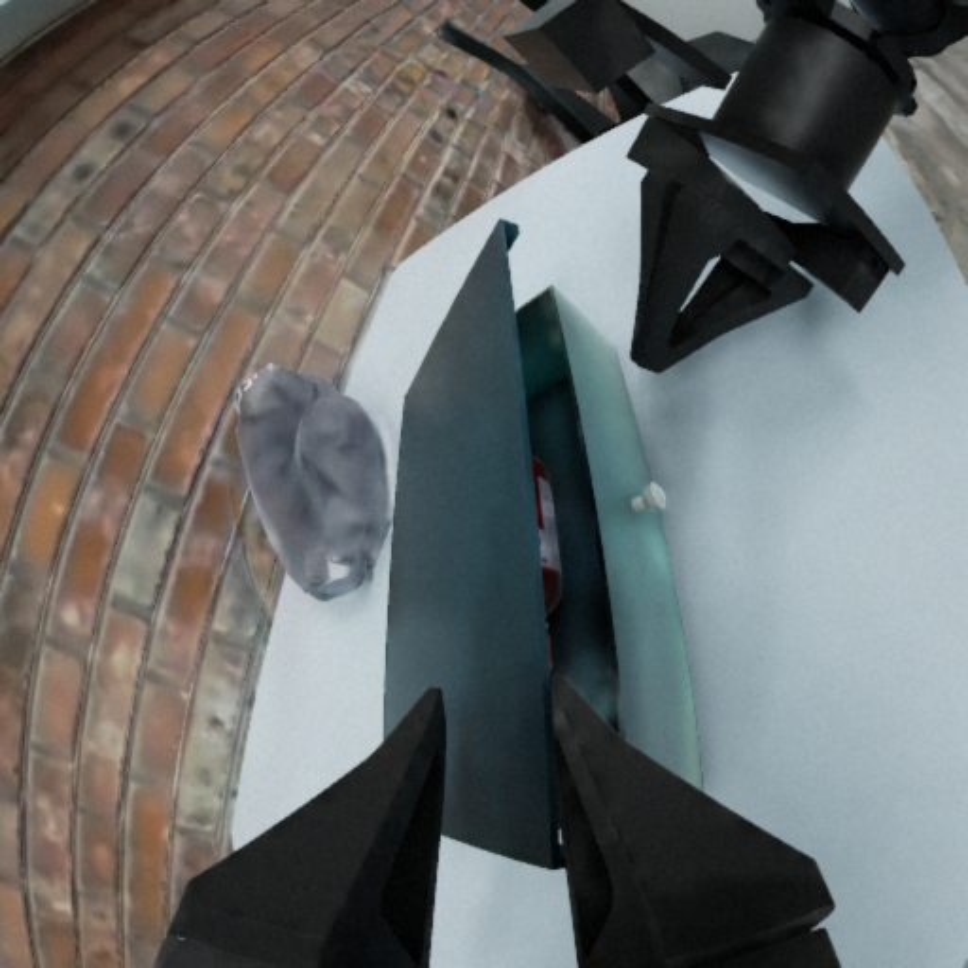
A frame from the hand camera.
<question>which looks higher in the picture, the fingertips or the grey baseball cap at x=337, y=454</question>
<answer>the grey baseball cap at x=337, y=454</answer>
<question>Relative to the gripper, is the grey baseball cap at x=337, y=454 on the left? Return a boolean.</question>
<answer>true</answer>
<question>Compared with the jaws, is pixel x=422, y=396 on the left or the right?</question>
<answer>left</answer>
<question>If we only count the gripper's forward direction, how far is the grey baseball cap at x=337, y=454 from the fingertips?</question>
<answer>27.4 centimetres</answer>
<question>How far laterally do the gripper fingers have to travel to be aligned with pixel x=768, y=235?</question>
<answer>9.4 centimetres to the right</answer>
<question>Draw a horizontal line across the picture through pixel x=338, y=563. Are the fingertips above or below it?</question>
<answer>below</answer>
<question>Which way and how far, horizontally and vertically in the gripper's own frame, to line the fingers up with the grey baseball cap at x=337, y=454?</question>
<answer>12.2 centimetres to the left, then 1.8 centimetres down</answer>
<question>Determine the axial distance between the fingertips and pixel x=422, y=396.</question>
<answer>17.9 centimetres</answer>
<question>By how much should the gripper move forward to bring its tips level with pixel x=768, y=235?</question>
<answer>6.9 centimetres</answer>
